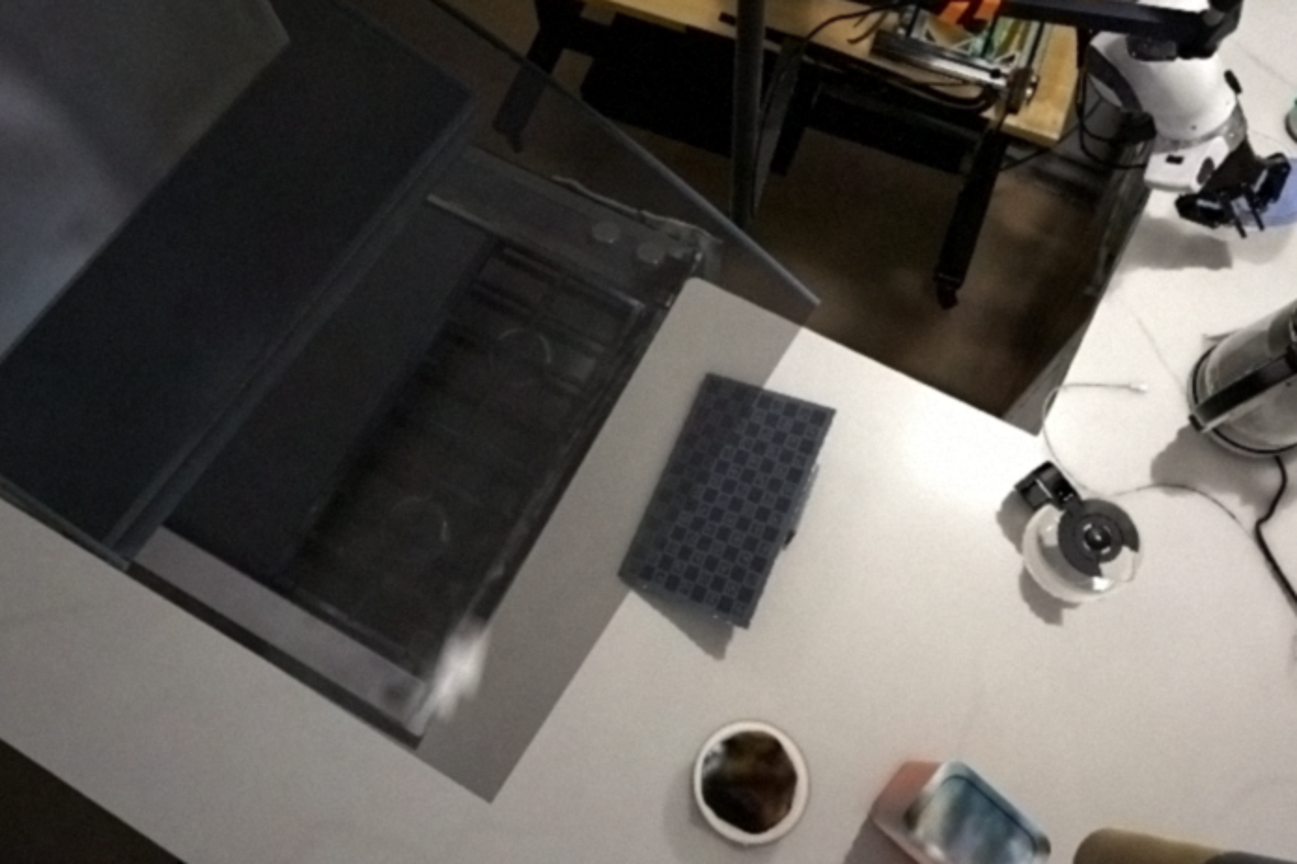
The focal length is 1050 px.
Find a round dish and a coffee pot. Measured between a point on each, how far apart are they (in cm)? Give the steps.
Round dish: at (721, 825), depth ≈ 119.2 cm
Coffee pot: at (1079, 555), depth ≈ 122.2 cm
Offset across the image ≈ 51.5 cm
Depth offset = 122.2 − 119.2 = 3.0 cm
Distance = √(offset across the image² + depth offset²) = √(51.5² + 3.0²) = 51.6 cm
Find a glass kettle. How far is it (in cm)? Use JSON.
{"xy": [1256, 390], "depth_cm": 116.8}
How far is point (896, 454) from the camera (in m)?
1.372
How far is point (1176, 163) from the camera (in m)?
1.230
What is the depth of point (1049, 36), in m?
1.761
